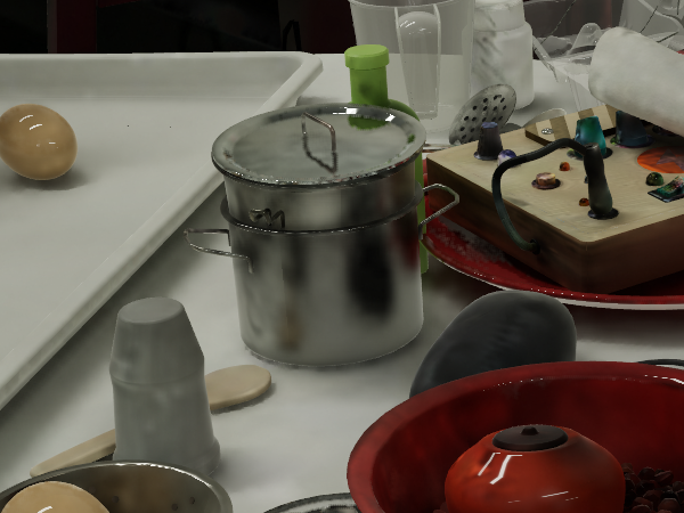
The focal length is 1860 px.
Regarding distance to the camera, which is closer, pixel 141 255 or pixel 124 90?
pixel 141 255

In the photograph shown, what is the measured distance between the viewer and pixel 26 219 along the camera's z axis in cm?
107.9

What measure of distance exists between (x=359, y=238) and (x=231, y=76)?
456 millimetres

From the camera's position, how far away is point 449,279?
0.958 meters

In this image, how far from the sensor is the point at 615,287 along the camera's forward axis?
0.884 meters

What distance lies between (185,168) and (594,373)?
0.484 m

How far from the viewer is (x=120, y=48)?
2726 millimetres

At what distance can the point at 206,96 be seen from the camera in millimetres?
1284

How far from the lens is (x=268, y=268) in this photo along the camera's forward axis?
2.806 feet

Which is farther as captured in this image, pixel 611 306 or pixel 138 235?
pixel 138 235

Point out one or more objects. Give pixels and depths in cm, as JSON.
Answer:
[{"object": "wooden spoon", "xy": [241, 384], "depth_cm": 84.3}, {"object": "pot lid", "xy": [367, 133], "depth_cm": 87.4}, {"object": "steel pot", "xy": [316, 299], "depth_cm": 85.3}]

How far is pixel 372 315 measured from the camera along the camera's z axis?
0.861 m

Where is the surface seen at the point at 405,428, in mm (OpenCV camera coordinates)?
(23, 63, 686)

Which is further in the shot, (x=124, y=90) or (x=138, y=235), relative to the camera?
(x=124, y=90)

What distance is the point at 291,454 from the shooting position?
2.587 feet

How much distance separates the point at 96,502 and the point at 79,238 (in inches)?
15.42

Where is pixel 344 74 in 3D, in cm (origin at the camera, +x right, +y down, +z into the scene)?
(0.2, -13.0, 133.5)

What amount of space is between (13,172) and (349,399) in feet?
1.336
